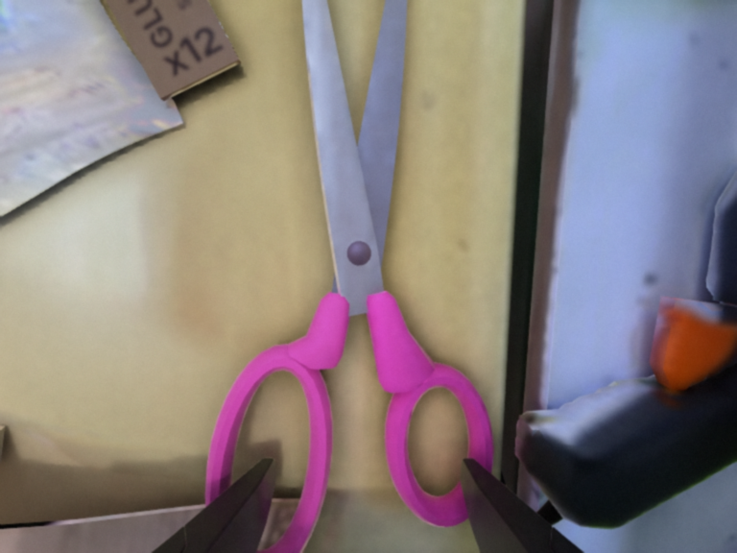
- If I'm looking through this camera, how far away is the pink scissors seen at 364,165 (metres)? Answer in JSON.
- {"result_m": 0.116}
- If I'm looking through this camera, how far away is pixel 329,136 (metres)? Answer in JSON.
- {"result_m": 0.111}
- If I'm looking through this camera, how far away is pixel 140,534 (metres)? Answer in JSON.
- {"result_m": 0.113}
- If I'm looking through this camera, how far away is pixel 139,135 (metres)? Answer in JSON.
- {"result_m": 0.118}
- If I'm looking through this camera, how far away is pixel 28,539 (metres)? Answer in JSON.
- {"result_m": 0.101}
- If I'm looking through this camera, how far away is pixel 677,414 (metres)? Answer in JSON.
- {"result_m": 0.096}
